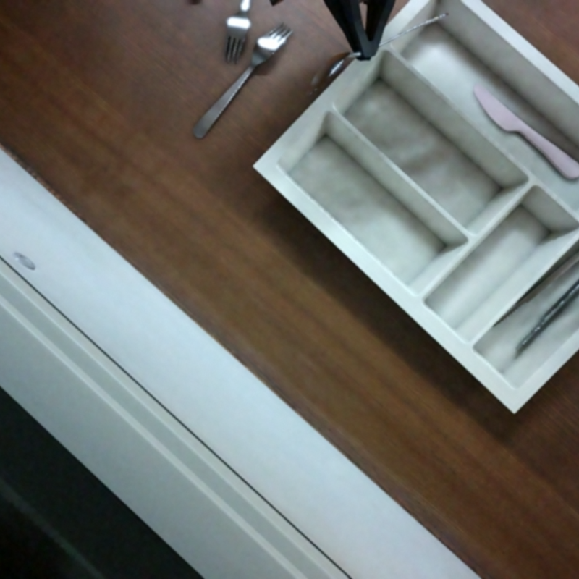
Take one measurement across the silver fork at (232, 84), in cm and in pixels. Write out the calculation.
Actual span ≈ 18.6 cm
Endpoints: (192, 132), (284, 25)
Span in pixels = sqrt((284 - 192)^2 + (132 - 25)^2) = 141 px
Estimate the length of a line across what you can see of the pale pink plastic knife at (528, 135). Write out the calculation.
Actual span ≈ 16.9 cm
Endpoints: (473, 91), (578, 176)
Span in pixels = sqrt((578 - 473)^2 + (176 - 91)^2) = 135 px
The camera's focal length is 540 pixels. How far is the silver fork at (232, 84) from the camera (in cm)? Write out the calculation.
Distance from the camera = focal length * actual span / span in pixels = 540 * 18.6 / 141 = 71.2 cm
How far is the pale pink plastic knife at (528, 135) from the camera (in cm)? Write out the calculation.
Distance from the camera = focal length * actual span / span in pixels = 540 * 16.9 / 135 = 67.6 cm
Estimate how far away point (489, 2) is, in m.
0.696
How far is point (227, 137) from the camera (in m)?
0.723
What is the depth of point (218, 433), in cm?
39.6
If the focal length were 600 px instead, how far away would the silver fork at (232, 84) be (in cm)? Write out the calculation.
Distance from the camera = focal length * actual span / span in pixels = 600 * 18.6 / 141 = 79.1 cm
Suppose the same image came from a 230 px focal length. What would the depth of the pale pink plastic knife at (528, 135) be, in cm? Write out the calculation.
Distance from the camera = focal length * actual span / span in pixels = 230 * 16.9 / 135 = 28.8 cm
